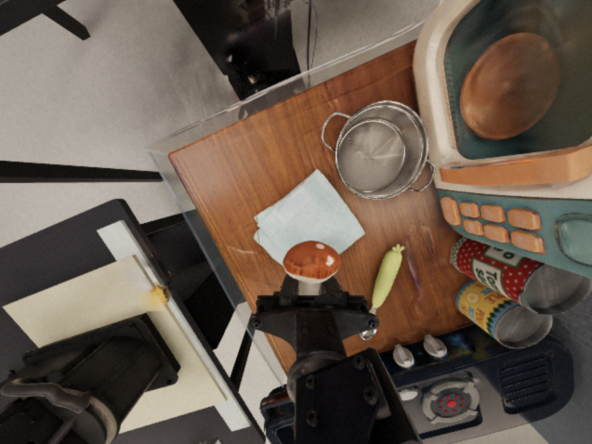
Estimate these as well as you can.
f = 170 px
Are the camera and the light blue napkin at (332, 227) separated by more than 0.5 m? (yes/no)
no

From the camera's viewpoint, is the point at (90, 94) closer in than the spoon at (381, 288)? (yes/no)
no

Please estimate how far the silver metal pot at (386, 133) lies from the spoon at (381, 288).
0.204 m

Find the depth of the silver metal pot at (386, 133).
0.213 m

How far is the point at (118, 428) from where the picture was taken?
0.194 m

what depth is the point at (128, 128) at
0.832 m

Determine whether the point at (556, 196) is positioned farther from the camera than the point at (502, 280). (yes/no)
no

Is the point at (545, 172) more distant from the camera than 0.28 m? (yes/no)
no

